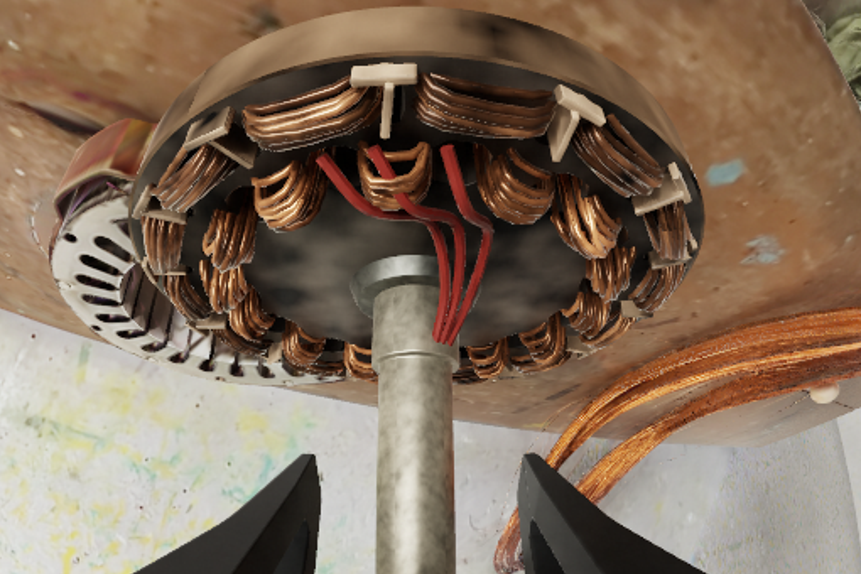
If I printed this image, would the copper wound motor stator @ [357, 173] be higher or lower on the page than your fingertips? The copper wound motor stator @ [357, 173] is higher in the image.
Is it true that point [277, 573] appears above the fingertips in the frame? No.
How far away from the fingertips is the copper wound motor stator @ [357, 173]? 0.066 meters in a straight line.
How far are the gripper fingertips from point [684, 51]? Distance is 0.124 meters.
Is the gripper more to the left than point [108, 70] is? No
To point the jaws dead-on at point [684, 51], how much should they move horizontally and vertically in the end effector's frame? Shift 0.070 meters right and 0.092 meters up.
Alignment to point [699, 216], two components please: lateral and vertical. 0.060 meters right and 0.056 meters up, roughly.
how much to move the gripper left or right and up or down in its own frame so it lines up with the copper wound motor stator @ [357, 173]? It's 0.011 meters left and 0.064 meters up.
